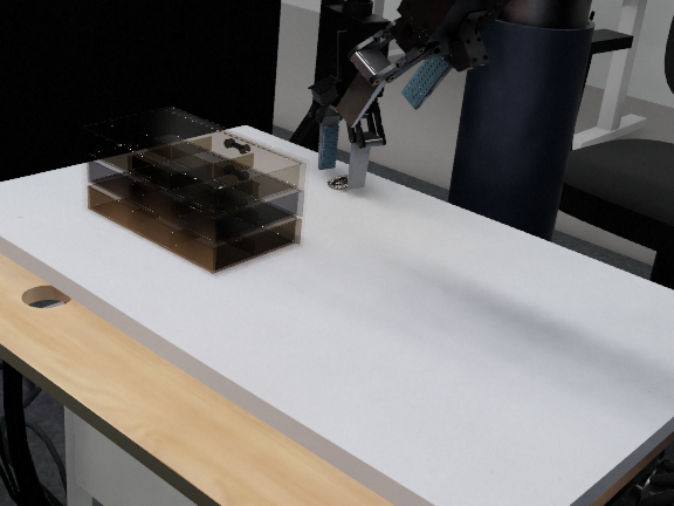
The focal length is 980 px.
Need the farther of the spot at pixel <455, 452> and the clear plastic organizer at <205, 180> from the camera.
clear plastic organizer at <205, 180>
is the spot at pixel <487, 248> more distant from the lens than the spot at pixel <129, 18>
Yes or no?
No
Looking at this photo, is the spot at pixel <143, 489> farther from the camera than the spot at pixel <283, 473>? Yes or no?
Yes
Which one is deeper in the image, the spot at pixel <577, 381> or the spot at pixel <332, 251>?
spot at pixel <332, 251>
Checking: how far is the clear plastic organizer at <205, 180> from the spot at pixel <455, 452>? I need it in inches. Digits only.
15.0
How far apart are the spot at pixel <143, 489> and the spot at pixel <332, 251> in real space, point to point? I need it in inches. Digits only.
15.4
